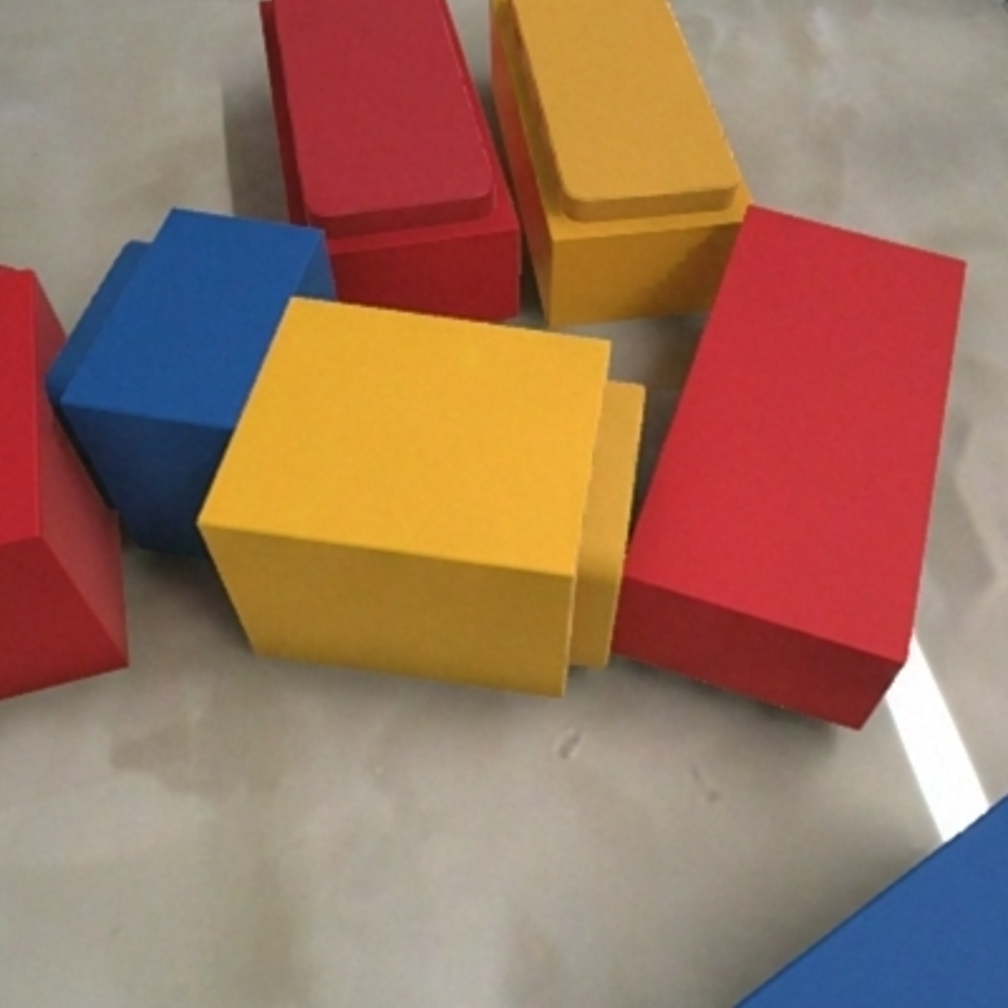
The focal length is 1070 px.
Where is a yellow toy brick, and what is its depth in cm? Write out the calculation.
Location: (469, 507)
Edges: (219, 467), (626, 525)
Apparent size = sqrt((626 - 219)^2 + (525 - 467)^2) = 411 px
Real size ≈ 4.3 cm
Depth = focal length * real size / apparent size = 1070 * 4.3 / 411 = 11.2 cm
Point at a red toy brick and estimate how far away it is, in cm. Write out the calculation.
Location: (850, 343)
Edges: (673, 419), (932, 502)
Apparent size = sqrt((932 - 673)^2 + (502 - 419)^2) = 272 px
Real size ≈ 3.2 cm
Depth = focal length * real size / apparent size = 1070 * 3.2 / 272 = 12.6 cm
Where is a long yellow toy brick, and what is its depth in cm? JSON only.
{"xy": [578, 89], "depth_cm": 16.8}
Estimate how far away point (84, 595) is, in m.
0.117
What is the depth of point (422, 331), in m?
0.125
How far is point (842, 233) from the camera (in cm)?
15.2
